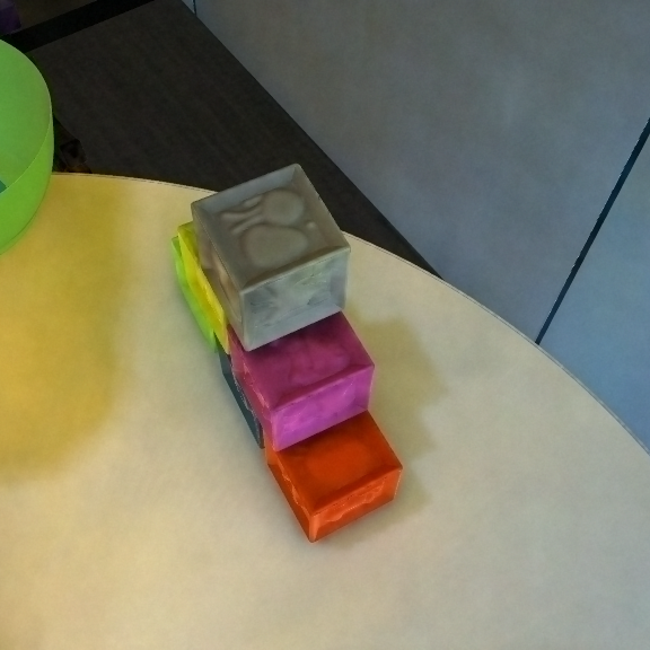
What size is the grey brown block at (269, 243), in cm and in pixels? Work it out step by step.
Actual size ≈ 7.4 cm
Opposite edges: (242, 182), (306, 326)
Size in pixels = √((306 − 242)² + (326 − 182)²) = 158 px
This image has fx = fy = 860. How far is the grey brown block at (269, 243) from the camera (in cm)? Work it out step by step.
Depth = focal length × actual size ÷ size in pixels = 860 × 7.4 ÷ 158 = 40.3 cm
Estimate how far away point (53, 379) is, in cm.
50.7
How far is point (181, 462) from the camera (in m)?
0.489
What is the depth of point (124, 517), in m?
0.471
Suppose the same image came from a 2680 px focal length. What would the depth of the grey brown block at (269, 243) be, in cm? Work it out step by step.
Depth = focal length × actual size ÷ size in pixels = 2680 × 7.4 ÷ 158 = 125.5 cm
